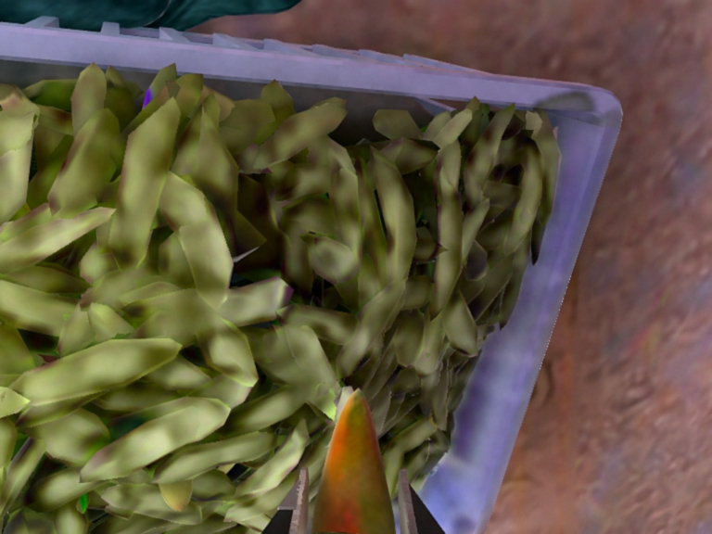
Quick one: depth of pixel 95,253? 201 mm
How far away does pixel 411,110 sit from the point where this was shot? 370 mm
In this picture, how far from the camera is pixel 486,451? 384 mm
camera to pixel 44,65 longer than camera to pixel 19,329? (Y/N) Y
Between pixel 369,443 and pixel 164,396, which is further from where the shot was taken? pixel 164,396
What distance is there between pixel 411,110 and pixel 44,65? 182 mm
